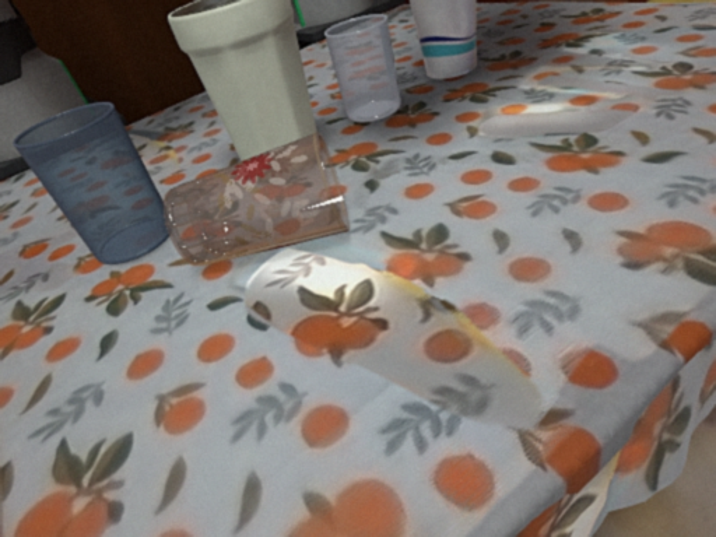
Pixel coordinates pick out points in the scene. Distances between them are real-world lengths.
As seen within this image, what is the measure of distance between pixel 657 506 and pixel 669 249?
254 millimetres

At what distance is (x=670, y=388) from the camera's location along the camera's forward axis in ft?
0.665

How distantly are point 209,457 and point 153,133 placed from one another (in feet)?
1.626

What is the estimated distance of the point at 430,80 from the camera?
524 millimetres

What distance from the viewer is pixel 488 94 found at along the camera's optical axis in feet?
1.502

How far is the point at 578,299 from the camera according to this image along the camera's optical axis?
0.237 metres

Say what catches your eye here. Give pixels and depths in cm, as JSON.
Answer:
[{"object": "translucent plastic cup", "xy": [358, 84], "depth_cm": 44.7}, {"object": "translucent floral cup", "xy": [281, 211], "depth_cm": 29.6}, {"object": "blue plastic cup", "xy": [115, 213], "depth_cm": 34.3}]

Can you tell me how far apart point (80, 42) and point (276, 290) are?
98.7cm

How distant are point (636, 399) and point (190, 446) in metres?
0.187

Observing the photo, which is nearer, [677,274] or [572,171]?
[677,274]

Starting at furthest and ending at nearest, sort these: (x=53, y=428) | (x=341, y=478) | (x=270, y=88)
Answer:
(x=270, y=88)
(x=53, y=428)
(x=341, y=478)

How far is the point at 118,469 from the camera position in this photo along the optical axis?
22.2 centimetres

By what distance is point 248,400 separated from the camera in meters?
0.236

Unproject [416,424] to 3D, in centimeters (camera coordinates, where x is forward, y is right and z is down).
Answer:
(20.5, 2.4, 6.4)

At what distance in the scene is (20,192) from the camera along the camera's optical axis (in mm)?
549

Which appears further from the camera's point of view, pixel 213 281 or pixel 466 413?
pixel 213 281

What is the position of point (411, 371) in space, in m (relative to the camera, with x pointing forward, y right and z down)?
(0.227, 0.024, 0.047)

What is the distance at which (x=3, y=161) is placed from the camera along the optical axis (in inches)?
23.69
